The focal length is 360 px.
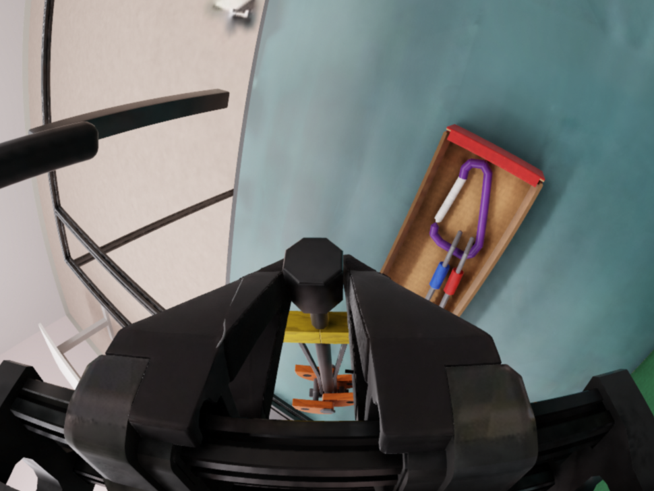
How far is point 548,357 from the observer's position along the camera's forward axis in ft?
0.92

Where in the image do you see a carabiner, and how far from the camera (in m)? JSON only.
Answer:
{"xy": [463, 173], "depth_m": 0.254}

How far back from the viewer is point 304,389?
0.49 metres

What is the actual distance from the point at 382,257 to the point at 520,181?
0.15m

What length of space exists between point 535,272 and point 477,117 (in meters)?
0.14

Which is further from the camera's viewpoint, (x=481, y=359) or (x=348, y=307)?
(x=348, y=307)

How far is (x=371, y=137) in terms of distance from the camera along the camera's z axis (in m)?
0.29

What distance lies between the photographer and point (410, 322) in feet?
0.23

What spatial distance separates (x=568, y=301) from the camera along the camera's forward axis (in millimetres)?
254

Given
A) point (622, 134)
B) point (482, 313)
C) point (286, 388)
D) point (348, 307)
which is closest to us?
point (348, 307)

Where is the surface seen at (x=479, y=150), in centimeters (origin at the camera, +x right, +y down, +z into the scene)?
(10.4, -6.4, 22.1)

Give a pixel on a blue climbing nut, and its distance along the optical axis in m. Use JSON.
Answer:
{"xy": [438, 279], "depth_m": 0.290}

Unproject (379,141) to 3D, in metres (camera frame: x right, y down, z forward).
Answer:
(0.044, -0.088, 0.290)

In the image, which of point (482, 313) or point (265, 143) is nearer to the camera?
point (482, 313)

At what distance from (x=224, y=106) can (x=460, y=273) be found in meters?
0.30

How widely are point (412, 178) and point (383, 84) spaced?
0.08 m

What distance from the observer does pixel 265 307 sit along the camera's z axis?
94 millimetres

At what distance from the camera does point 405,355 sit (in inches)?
2.36

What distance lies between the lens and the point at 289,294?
12.1 centimetres
